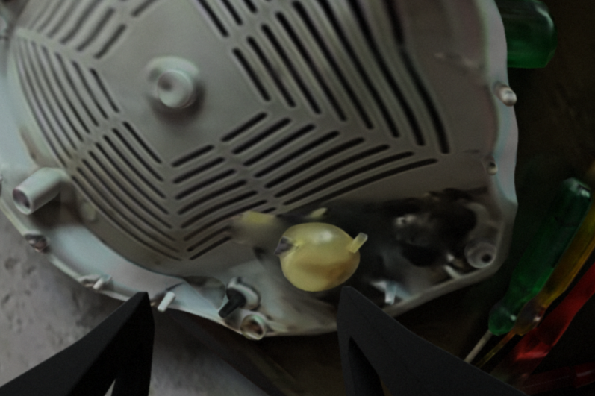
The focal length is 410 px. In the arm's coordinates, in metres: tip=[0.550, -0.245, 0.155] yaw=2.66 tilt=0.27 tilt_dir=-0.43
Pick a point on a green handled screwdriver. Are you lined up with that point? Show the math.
Green handled screwdriver: at (569, 193)
Spot straight below the gripper: (288, 188)
Error right in the image: about 0.142 m
Error up in the image: about 0.007 m
Image right, in the arm's axes = (cos(yaw), sin(yaw)) = (cos(2.66), sin(2.66)) = (-0.886, 0.463)
Image up, in the arm's axes = (-sin(yaw), cos(yaw)) = (-0.463, -0.886)
Move = error right * image right + error up * image up = 0.142 * (-0.886, 0.463) + 0.007 * (-0.463, -0.886) = (-0.129, 0.060) m
New position = tip + move = (0.550, -0.245) + (-0.129, 0.060) = (0.421, -0.185) m
Distance to move = sqrt((-0.129)^2 + 0.060^2) = 0.142 m
Lined up (within 0.02 m)? 0.142 >= 0.02, so no
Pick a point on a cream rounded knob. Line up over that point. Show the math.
Cream rounded knob: at (320, 258)
Spot straight below the gripper: (288, 188)
Error right in the image: about 0.018 m
Error up in the image: about -0.031 m
Image right, in the arm's axes = (cos(yaw), sin(yaw)) = (cos(2.66), sin(2.66)) = (-0.886, 0.463)
Image up, in the arm's axes = (-sin(yaw), cos(yaw)) = (-0.463, -0.886)
Move = error right * image right + error up * image up = 0.018 * (-0.886, 0.463) + (-0.031) * (-0.463, -0.886) = (-0.002, 0.036) m
New position = tip + move = (0.550, -0.245) + (-0.002, 0.036) = (0.548, -0.209) m
Distance to move = sqrt((-0.002)^2 + 0.036^2) = 0.036 m
Already lined up (within 0.02 m)? 0.036 >= 0.02, so no
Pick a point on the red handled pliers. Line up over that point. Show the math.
Red handled pliers: at (540, 344)
Spot straight below the gripper: (288, 188)
Error right in the image: about 0.174 m
Error up in the image: about -0.104 m
Image right, in the arm's axes = (cos(yaw), sin(yaw)) = (cos(2.66), sin(2.66)) = (-0.886, 0.463)
Image up, in the arm's axes = (-sin(yaw), cos(yaw)) = (-0.463, -0.886)
Move = error right * image right + error up * image up = 0.174 * (-0.886, 0.463) + (-0.104) * (-0.463, -0.886) = (-0.106, 0.173) m
New position = tip + move = (0.550, -0.245) + (-0.106, 0.173) = (0.444, -0.072) m
Distance to move = sqrt((-0.106)^2 + 0.173^2) = 0.203 m
Already lined up (within 0.02 m)? 0.203 >= 0.02, so no
